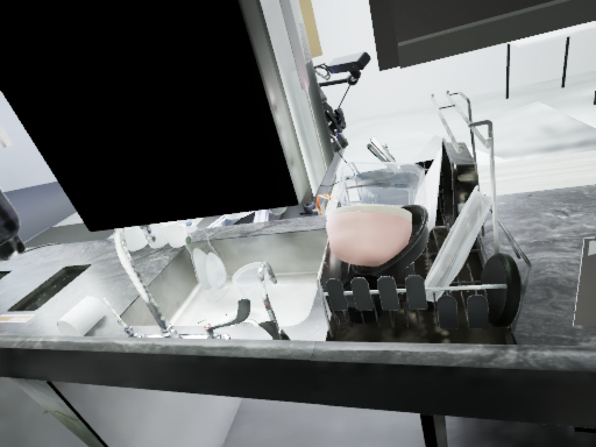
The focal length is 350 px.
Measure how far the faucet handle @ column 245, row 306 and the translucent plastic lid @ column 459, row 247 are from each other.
Approximately 390 mm
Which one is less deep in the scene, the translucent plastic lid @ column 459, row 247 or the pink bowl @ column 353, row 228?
The translucent plastic lid
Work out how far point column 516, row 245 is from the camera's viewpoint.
Approximately 498 mm
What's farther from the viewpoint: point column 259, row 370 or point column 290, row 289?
Point column 290, row 289
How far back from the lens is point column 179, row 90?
Approximately 354 mm
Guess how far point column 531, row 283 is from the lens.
Approximately 650 mm
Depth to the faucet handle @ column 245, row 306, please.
Approximately 663 mm
